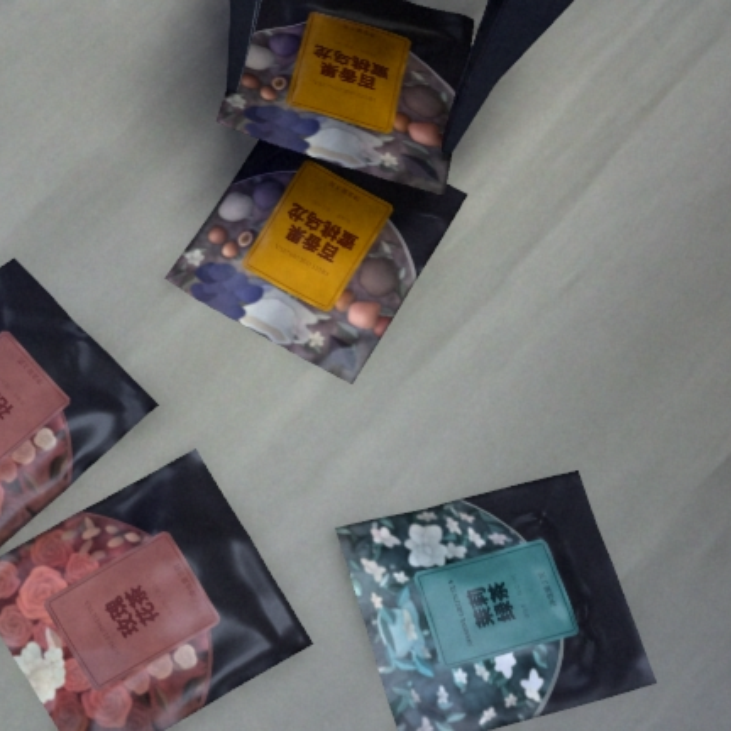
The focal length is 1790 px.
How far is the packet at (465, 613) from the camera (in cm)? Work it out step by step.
Actual size ≈ 9.1 cm
Endpoints: (370, 641), (615, 571)
Size in pixels = √((615 - 370)² + (641 - 571)²) = 255 px
Depth = focal length · actual size / size in pixels = 1790 · 9.1 / 255 = 63.9 cm
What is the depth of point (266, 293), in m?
0.662
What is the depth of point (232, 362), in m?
0.654
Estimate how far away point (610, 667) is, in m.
0.615
